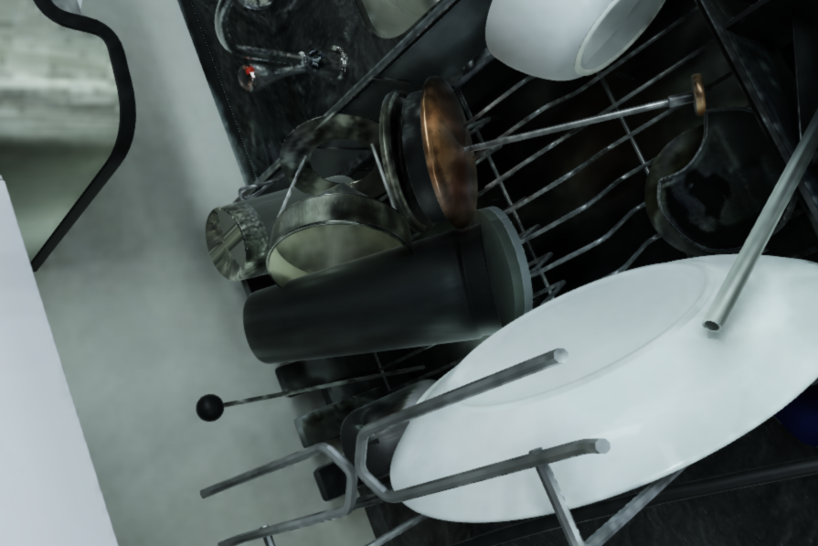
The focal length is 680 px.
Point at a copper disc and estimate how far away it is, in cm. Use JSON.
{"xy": [439, 156], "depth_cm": 41.9}
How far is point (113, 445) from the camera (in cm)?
50.1
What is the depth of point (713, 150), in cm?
39.4
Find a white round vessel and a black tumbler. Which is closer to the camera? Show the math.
White round vessel: at (559, 16), depth ~ 35.9 cm
Black tumbler: at (493, 268), depth ~ 46.4 cm
Comparison: 35.9 < 46.4
Answer: white round vessel
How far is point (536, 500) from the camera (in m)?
0.261
